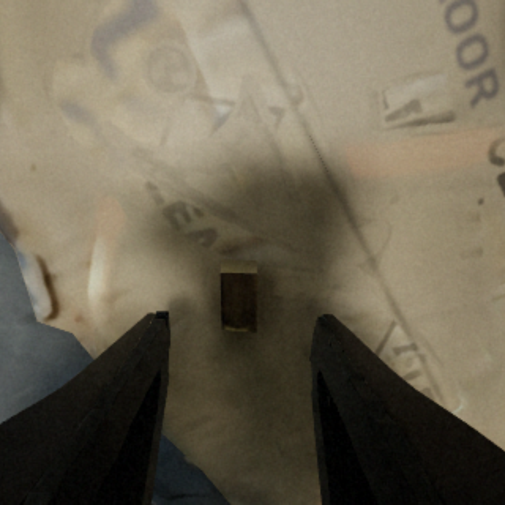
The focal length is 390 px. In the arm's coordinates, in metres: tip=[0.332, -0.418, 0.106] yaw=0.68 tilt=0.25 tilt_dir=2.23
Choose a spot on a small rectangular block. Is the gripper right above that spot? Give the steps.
Small rectangular block: at (243, 305)
Where the gripper would land: (241, 305)
Offset right in the image ≈ 0.001 m
Offset up in the image ≈ 0.001 m
Image right, in the arm's axes = (cos(yaw), sin(yaw)) = (cos(0.68), sin(0.68)) = (0.778, 0.629)
Image up, in the arm's axes = (-sin(yaw), cos(yaw)) = (-0.629, 0.778)
Move = offset right · image right + offset up · image up = 0.001 · (0.778, 0.629) + 0.001 · (-0.629, 0.778) = (0.000, 0.001) m
Goal = tip + move = (0.332, -0.418) + (0.000, 0.001) = (0.332, -0.417) m
Distance to move = √(0.000² + 0.001²) = 0.001 m
Lined up (within 0.02 m)? 0.001 < 0.02, so yes
